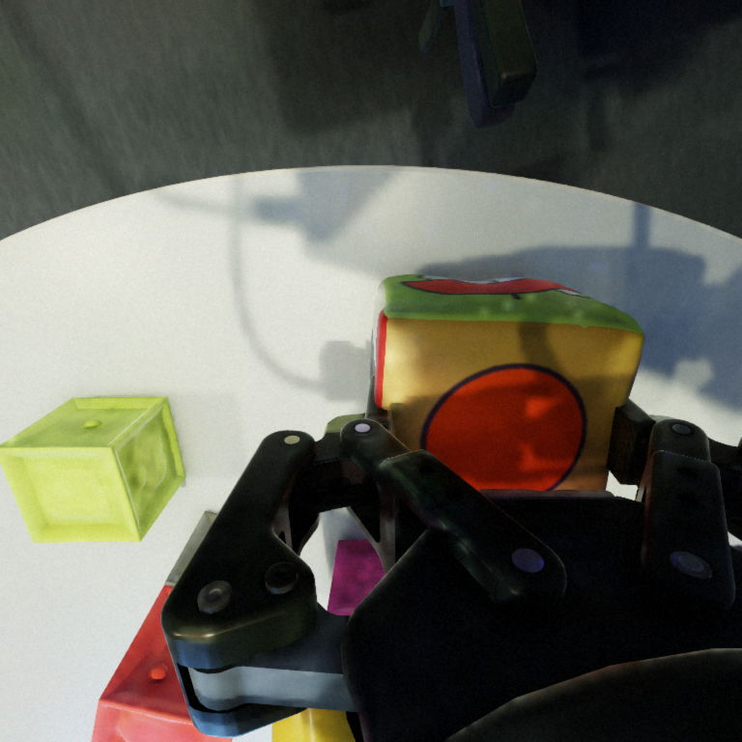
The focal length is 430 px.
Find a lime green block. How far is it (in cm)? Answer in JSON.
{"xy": [81, 484], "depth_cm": 19.9}
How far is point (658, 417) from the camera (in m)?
0.129
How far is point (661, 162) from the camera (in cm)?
83.8
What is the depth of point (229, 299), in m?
0.216
